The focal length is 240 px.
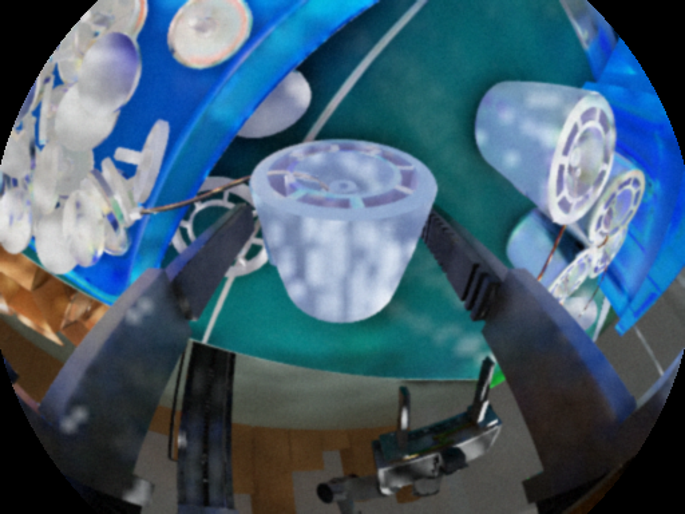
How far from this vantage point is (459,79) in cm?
8.1

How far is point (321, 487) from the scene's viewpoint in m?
0.41

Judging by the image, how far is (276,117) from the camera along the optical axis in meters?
0.08

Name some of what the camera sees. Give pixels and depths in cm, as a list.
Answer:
- white disc (150,170): 5.8 cm
- fan housing (349,190): 7.7 cm

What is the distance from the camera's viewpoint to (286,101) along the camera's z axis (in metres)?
0.07

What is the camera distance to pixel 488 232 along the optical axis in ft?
0.47

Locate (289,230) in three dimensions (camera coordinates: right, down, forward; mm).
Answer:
(-13, -6, 59)

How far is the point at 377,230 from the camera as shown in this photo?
0.183ft

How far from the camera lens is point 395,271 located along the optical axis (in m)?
0.07

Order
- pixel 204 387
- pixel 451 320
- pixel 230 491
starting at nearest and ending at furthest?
1. pixel 451 320
2. pixel 230 491
3. pixel 204 387

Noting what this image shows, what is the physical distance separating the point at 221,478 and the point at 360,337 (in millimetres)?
613

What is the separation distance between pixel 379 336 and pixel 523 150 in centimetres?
17.5

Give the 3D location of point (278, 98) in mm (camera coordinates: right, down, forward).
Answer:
(-21, -53, 68)

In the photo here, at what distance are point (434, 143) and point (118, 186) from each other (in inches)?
5.36

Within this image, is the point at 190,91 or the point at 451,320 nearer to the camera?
the point at 190,91

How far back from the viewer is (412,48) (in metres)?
0.07

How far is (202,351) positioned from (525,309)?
31.55 inches

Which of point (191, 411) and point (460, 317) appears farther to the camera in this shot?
point (191, 411)
